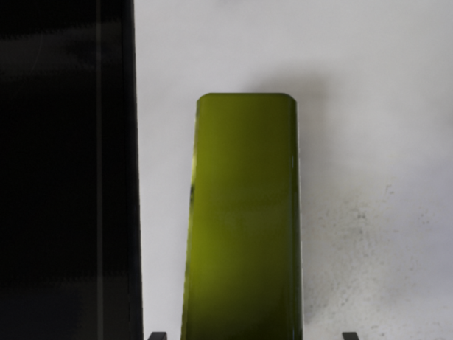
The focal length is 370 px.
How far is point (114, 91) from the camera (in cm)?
26.2
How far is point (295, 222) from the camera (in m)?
0.181
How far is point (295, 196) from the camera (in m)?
0.185
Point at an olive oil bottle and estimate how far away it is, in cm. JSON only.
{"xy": [219, 331], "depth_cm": 16.4}
